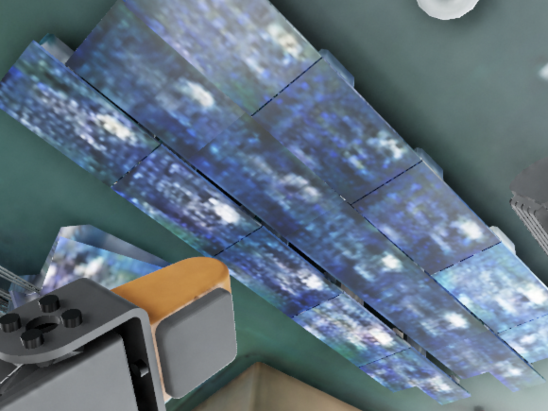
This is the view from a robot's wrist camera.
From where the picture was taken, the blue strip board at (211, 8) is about 14.7 centimeters away.
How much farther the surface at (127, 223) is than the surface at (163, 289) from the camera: 8.3 centimeters.
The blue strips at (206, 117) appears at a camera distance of 16.9 centimeters.
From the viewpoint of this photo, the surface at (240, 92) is 16.1 centimeters away.
